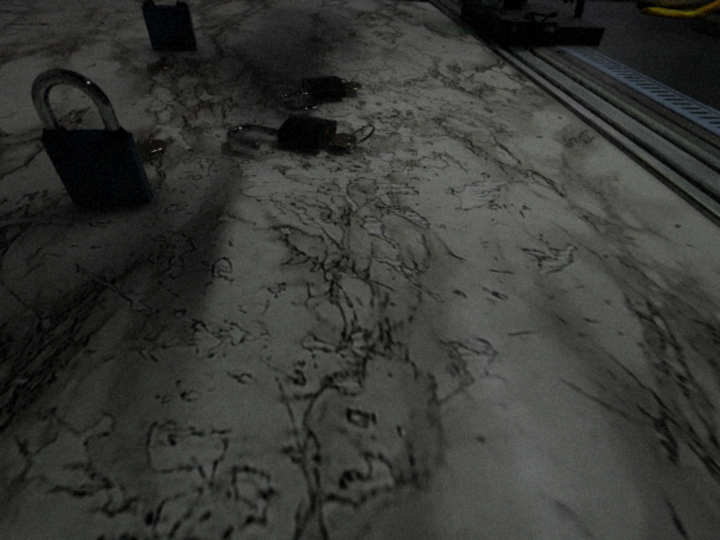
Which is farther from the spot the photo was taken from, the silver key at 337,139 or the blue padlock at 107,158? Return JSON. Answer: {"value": "silver key"}
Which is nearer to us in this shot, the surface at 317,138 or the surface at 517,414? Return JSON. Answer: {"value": "surface at 517,414"}
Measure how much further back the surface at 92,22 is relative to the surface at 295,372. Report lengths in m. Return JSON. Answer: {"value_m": 0.363}
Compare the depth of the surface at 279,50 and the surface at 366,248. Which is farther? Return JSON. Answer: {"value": "surface at 279,50"}
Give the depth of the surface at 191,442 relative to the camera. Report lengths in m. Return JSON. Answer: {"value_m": 0.115}
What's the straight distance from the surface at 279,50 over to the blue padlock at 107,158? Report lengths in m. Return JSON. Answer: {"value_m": 0.321}
